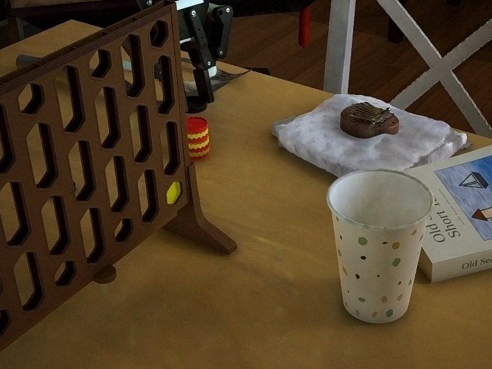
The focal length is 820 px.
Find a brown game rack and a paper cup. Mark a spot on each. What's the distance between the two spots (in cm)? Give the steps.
Brown game rack: at (108, 43), depth ~ 63.2 cm
Paper cup: at (369, 247), depth ~ 65.6 cm
Offset across the image ~ 25.8 cm
Depth offset = 65.6 - 63.2 = 2.4 cm
Distance = sqrt(offset across the image**2 + depth offset**2) = sqrt(25.8**2 + 2.4**2) = 25.9 cm
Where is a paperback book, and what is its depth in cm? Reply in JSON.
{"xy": [485, 227], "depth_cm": 78.3}
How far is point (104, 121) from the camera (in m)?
1.025
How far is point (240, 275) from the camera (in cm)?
76.8
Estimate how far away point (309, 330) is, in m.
0.704
